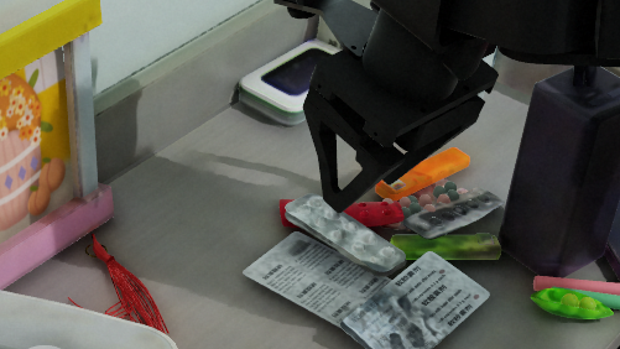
How far off is pixel (475, 128) from the dark purple block at pixel (558, 154), in mm? Just the number.
193
Find the depth of the dark purple block at pixel (558, 154). [mm] Just the number.
932
Tell me the distance between the camera and pixel (506, 51). [mm] Just the number.
800
Tell me how far into the scene the silver blister pack at pixel (312, 272) sits, measured from the camera. [mm] Just the number.
943
What's the distance to pixel (552, 160) from the camera position, in mm? Just the number.
938
For pixel (572, 112) and pixel (182, 110), which is farther from the camera?
pixel (182, 110)
How far away does the white blister pack at pixel (376, 255) sit from the point where this was shot, in mm? Just the number.
950
